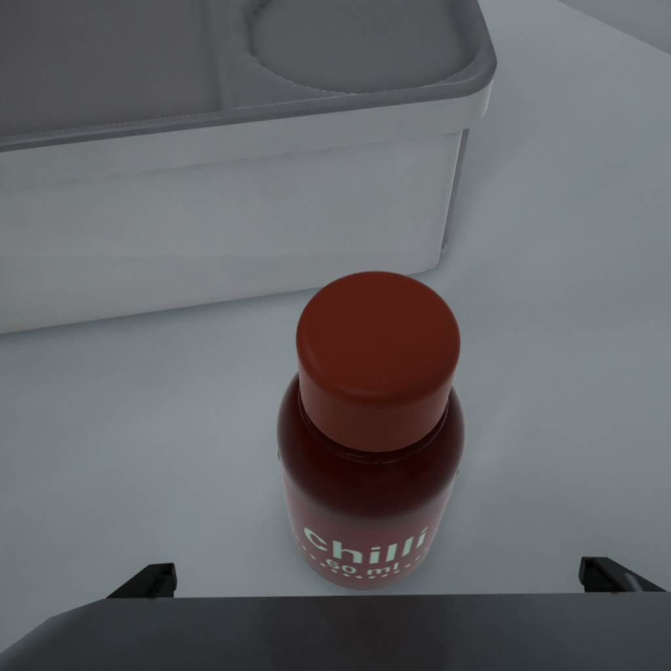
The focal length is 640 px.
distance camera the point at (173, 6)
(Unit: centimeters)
The camera is 22.5 centimeters from the point at (173, 6).

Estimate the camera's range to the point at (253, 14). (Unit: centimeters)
I'd say 22.1 centimeters.

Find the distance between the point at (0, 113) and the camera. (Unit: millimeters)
The point at (0, 113) sits about 190 millimeters away.

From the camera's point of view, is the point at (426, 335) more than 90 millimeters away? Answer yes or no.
Yes.

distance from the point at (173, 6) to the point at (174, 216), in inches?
Estimated: 3.1 inches.

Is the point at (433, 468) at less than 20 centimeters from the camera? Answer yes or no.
Yes.

